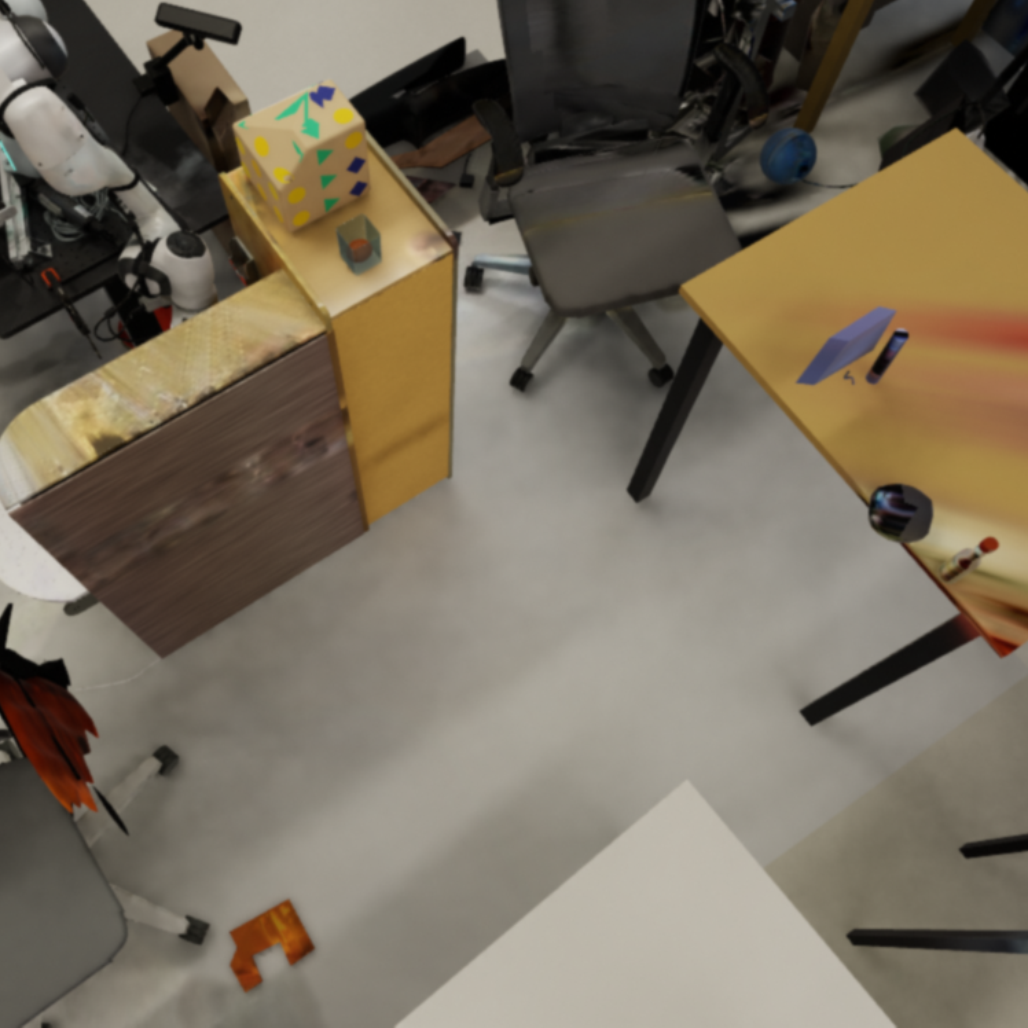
[request] Planning a pinch grasp on the blue ball at <778, 157>: how wide is it?
[reply] 0.16 metres
[request] Between the orange bracket at <257, 939> and the blue ball at <778, 157>, what's closest to the camera?
[reply] The orange bracket
[request] Which sits further from the lens, the clear cup at <362, 228> or the chair at <599, 29>?
[reply] The chair
